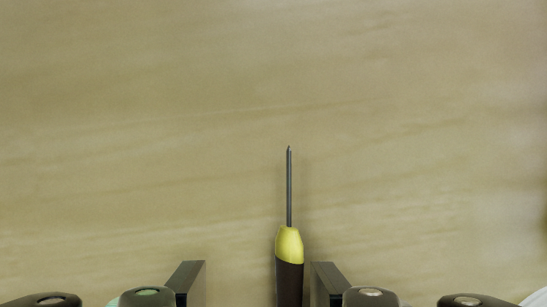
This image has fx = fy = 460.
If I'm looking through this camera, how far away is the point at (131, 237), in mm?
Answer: 152 millimetres
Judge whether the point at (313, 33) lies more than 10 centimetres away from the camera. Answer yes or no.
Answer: Yes
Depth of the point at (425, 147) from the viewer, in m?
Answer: 0.163 metres
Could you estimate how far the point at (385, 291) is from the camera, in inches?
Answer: 4.0 inches
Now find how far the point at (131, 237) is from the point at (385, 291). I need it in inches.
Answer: 3.5 inches
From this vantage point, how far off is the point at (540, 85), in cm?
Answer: 16.7 centimetres
